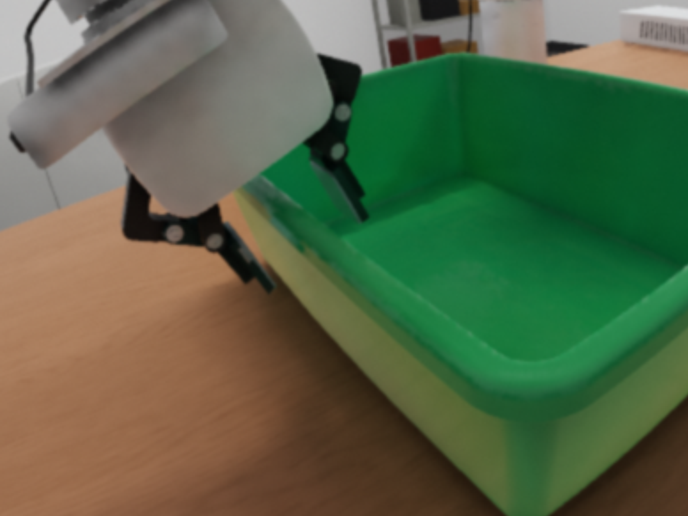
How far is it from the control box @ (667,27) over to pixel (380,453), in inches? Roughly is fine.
Approx. 44 in.
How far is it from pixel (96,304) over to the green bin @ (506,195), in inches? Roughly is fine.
Approx. 16 in.
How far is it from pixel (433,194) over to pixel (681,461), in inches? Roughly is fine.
Approx. 14 in.
